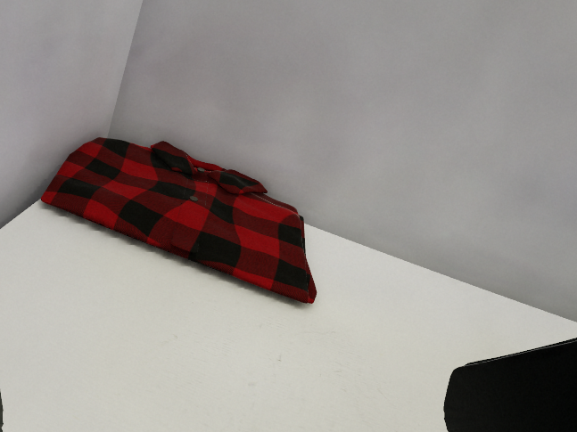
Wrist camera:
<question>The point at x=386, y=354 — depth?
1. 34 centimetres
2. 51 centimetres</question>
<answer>2. 51 centimetres</answer>
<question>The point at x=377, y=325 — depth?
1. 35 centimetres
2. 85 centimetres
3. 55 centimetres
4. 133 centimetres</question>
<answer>3. 55 centimetres</answer>
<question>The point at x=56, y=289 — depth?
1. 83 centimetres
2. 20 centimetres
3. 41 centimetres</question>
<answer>3. 41 centimetres</answer>
